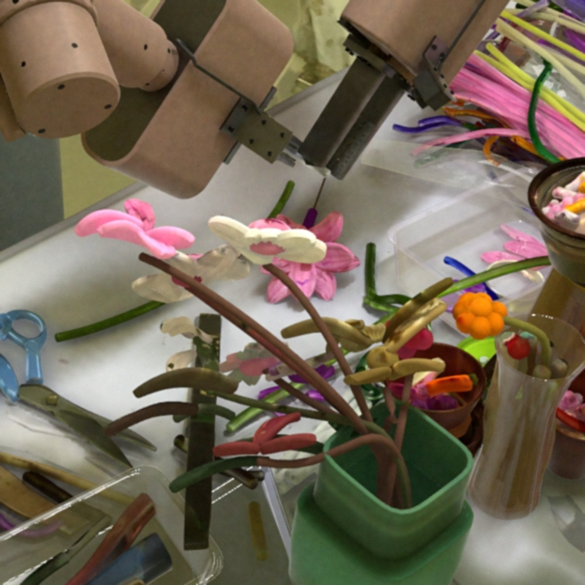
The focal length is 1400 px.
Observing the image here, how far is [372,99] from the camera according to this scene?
109.7 cm

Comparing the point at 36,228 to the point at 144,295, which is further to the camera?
the point at 36,228

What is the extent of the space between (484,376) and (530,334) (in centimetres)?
6.1

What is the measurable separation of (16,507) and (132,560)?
105 mm

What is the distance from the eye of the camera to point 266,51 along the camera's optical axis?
38.49 inches

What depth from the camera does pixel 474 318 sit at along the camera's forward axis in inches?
35.83

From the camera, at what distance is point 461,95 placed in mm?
1294

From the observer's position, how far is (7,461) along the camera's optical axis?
1015mm

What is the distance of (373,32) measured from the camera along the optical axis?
1.008 m

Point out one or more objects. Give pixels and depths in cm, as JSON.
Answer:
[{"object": "empty clear bag", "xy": [413, 159], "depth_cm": 128.8}, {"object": "orange flower", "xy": [474, 308], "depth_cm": 91.0}, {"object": "red pliers", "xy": [123, 537], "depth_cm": 94.4}, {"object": "dark tapered container", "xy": [562, 257], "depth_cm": 99.8}]

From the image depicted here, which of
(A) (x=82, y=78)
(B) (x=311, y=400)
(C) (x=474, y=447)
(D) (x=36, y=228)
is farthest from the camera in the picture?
(D) (x=36, y=228)

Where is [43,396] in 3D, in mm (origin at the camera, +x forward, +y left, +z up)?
(1058, 189, -79)

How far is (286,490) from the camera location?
1.010m

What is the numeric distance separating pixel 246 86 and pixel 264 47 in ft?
0.099

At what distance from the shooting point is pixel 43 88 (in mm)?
757

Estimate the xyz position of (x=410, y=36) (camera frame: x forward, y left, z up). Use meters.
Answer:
(1.029, -0.087, 0.188)

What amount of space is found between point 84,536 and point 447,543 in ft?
0.814

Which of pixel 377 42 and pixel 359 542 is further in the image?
pixel 377 42
